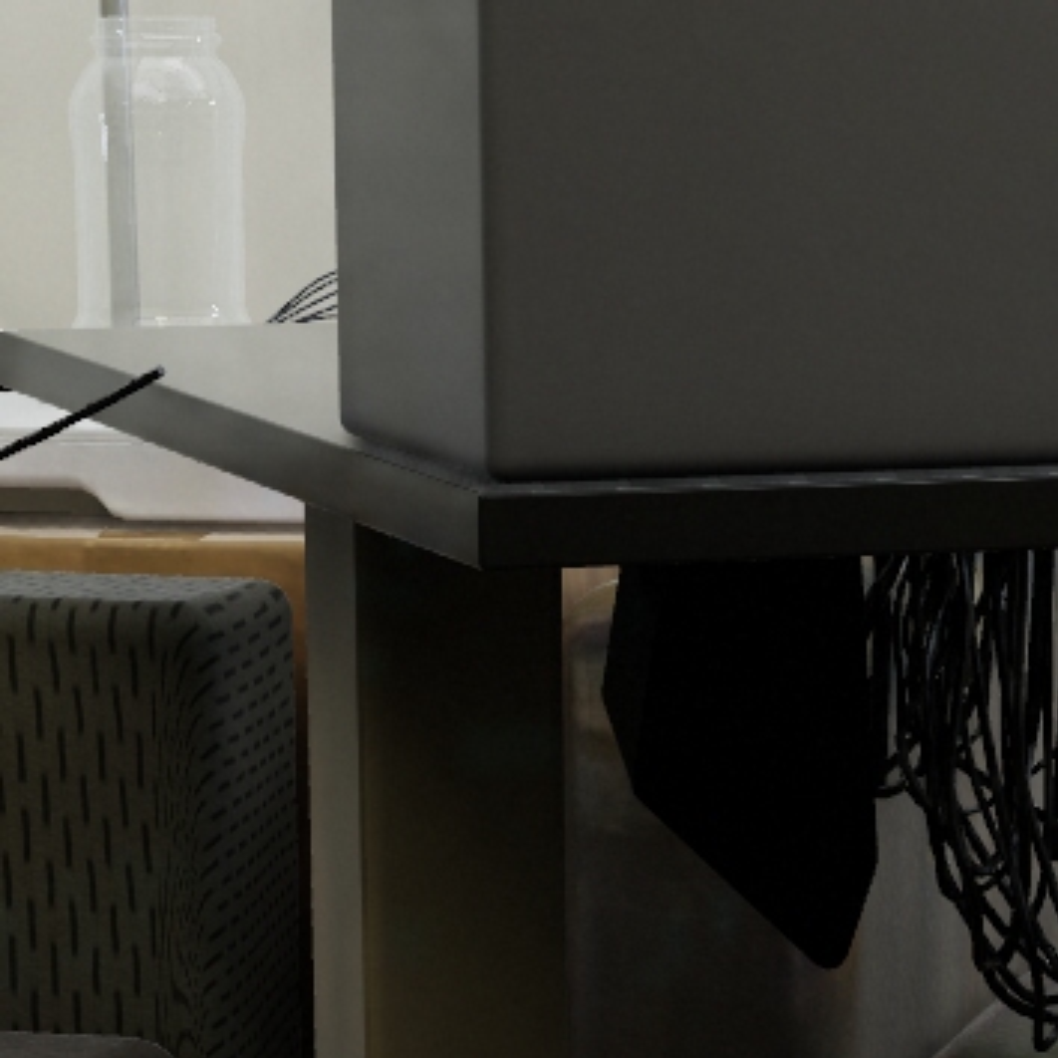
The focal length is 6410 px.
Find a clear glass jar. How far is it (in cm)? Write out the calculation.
Location: (144, 267)
Edge pixels: (75, 173), (241, 168)
Size in pixels = sqrt((241 - 75)**2 + (173 - 168)**2) = 166 px
Physical size ~ 7.9 cm
Distance from the camera = focal length * physical size / size in pixels = 6410 * 7.9 / 166 = 305.1 cm
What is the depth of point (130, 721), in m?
2.581
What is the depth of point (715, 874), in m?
2.662
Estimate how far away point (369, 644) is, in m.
2.109
